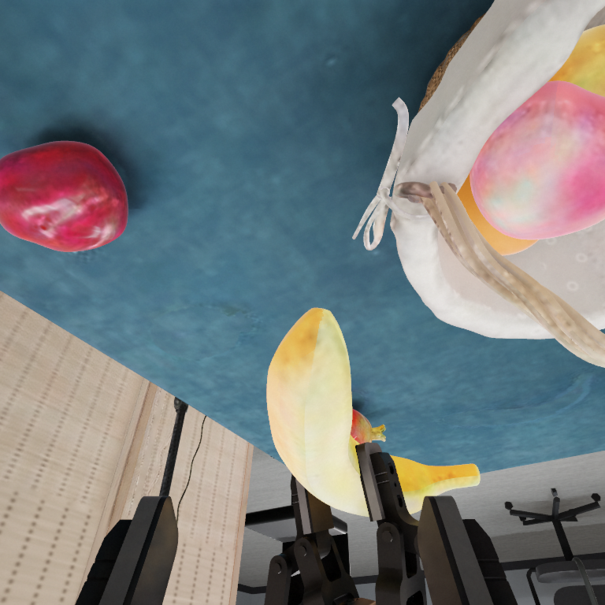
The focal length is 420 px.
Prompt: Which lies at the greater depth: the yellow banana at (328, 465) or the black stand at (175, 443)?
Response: It would be the black stand.

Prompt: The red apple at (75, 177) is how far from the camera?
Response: Roughly 27.3 centimetres.

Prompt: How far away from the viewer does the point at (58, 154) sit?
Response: 27.4 centimetres.

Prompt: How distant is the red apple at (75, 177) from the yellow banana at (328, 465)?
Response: The distance is about 23.6 centimetres.

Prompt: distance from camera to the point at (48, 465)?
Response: Looks like 90.9 centimetres.

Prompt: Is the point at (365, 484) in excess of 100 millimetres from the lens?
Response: Yes.

